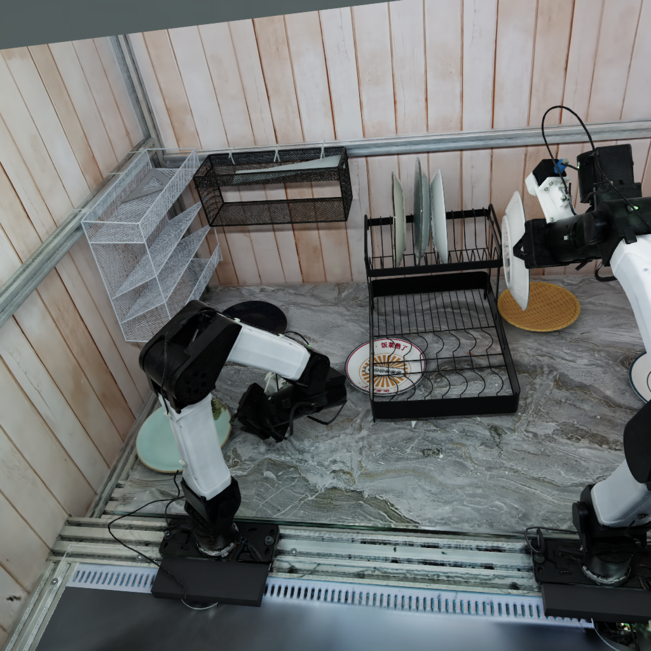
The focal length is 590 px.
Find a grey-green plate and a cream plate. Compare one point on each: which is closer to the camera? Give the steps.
Grey-green plate: pixel (419, 217), depth ≈ 127.0 cm
Cream plate: pixel (398, 252), depth ≈ 113.9 cm
Compare the depths: 113.9 < 127.0
Answer: cream plate
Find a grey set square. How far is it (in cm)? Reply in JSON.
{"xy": [161, 178], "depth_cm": 130.5}
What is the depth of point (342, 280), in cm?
160.1
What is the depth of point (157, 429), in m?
1.24
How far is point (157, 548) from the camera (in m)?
1.04
